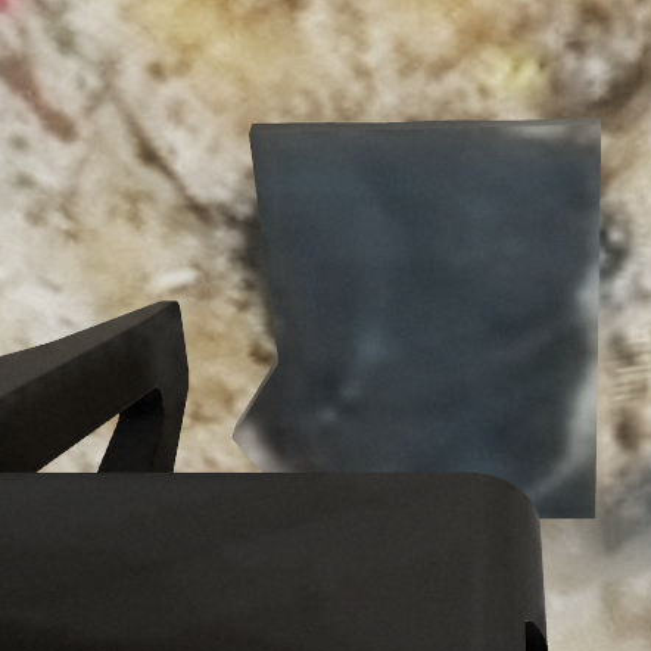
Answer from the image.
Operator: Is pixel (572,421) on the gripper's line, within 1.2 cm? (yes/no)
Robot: No
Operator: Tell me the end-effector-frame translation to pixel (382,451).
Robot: Left by 1.1 cm; down by 2.8 cm; forward by 1.0 cm
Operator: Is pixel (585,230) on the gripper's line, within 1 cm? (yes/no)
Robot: No
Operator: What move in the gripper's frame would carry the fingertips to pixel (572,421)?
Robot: Right by 2.0 cm; down by 2.2 cm; forward by 1.0 cm
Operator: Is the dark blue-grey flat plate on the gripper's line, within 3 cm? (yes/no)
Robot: Yes
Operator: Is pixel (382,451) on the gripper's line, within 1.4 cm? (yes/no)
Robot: No
